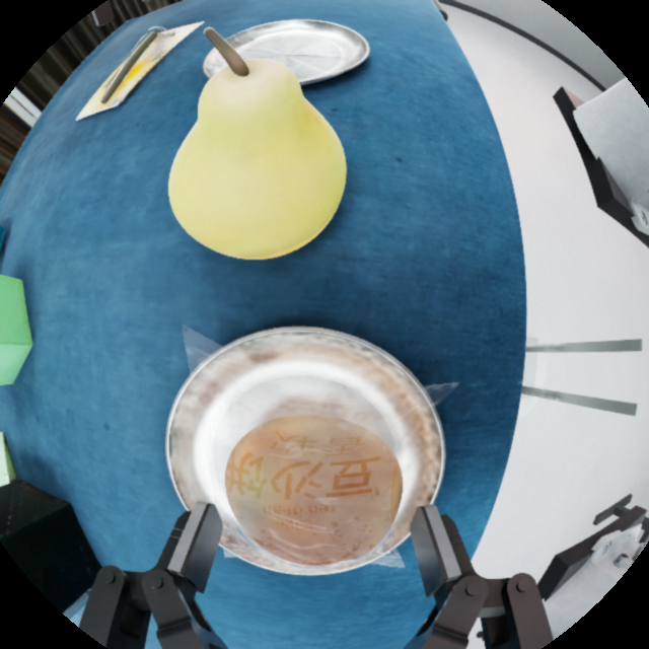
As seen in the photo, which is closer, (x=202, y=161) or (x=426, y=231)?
(x=202, y=161)

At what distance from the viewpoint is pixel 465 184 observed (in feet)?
0.446

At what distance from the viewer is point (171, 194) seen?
0.271 ft

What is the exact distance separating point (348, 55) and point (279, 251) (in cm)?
20.4

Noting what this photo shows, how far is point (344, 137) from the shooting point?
138mm

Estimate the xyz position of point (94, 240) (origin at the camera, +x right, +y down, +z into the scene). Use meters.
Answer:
(-0.159, -0.058, 0.132)

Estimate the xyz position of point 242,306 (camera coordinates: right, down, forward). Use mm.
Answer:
(-40, -9, 129)

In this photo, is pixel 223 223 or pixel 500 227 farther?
pixel 500 227

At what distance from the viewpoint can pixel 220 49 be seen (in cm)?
4.2

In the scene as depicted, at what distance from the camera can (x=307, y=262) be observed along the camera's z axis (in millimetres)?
131

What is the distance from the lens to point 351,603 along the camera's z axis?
11.3 cm

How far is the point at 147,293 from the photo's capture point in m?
0.129

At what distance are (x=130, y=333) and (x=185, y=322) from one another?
0.129 feet

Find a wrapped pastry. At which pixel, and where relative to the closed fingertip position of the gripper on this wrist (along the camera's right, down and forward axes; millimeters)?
(339, 477), offset (9, -26, -9)

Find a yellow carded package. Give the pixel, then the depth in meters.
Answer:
(119, 98), 0.139 meters

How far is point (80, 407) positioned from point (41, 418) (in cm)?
6.9

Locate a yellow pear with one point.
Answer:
[235,191]

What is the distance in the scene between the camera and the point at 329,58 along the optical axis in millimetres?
144

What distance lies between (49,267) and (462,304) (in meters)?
0.296
